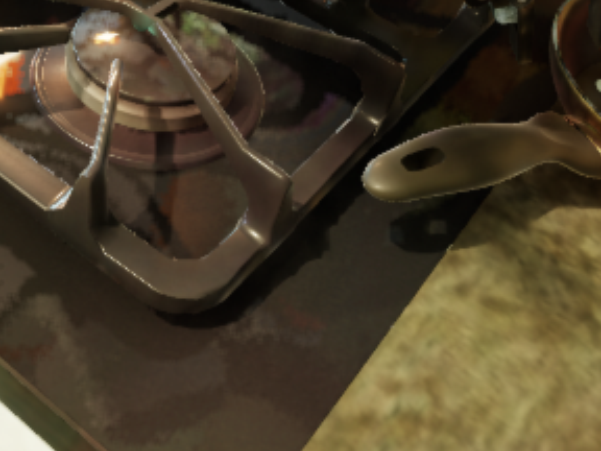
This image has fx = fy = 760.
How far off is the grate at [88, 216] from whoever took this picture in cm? 28.6
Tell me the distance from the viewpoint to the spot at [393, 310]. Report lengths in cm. 34.9
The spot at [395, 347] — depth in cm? 33.8
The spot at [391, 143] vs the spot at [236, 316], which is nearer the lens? spot at [236, 316]
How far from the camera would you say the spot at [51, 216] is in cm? 29.6
